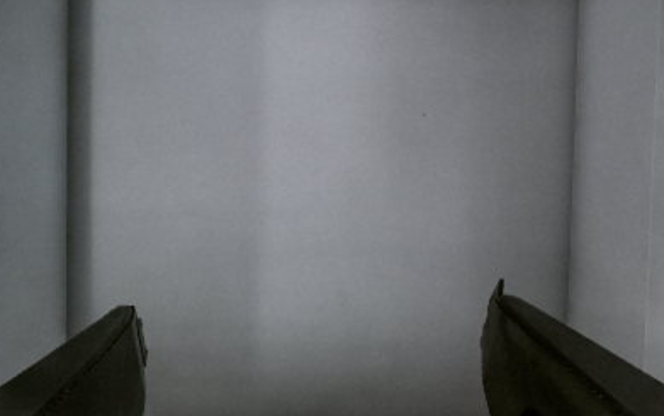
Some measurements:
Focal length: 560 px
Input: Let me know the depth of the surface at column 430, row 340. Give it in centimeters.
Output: 35.8
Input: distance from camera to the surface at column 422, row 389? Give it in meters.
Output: 0.357
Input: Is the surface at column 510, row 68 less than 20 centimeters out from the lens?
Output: No
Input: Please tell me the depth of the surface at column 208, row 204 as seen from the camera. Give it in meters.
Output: 0.355
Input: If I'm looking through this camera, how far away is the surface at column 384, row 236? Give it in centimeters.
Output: 36.0
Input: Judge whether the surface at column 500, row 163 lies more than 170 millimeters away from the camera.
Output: Yes
